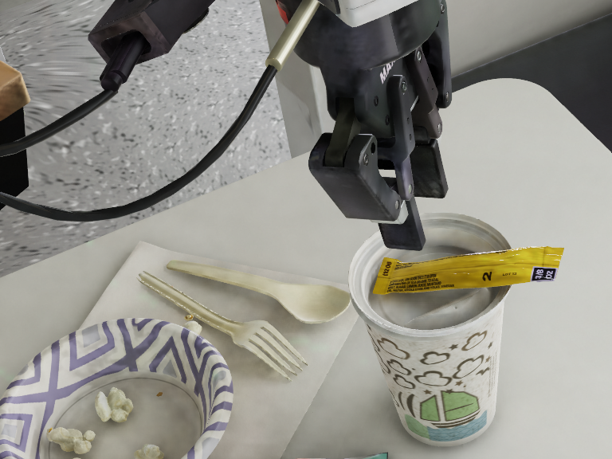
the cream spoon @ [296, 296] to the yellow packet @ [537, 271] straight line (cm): 23
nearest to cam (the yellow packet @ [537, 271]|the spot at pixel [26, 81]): yellow packet @ [537, 271]
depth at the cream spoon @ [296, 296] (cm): 93
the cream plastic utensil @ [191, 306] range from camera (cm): 94
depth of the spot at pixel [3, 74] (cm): 119
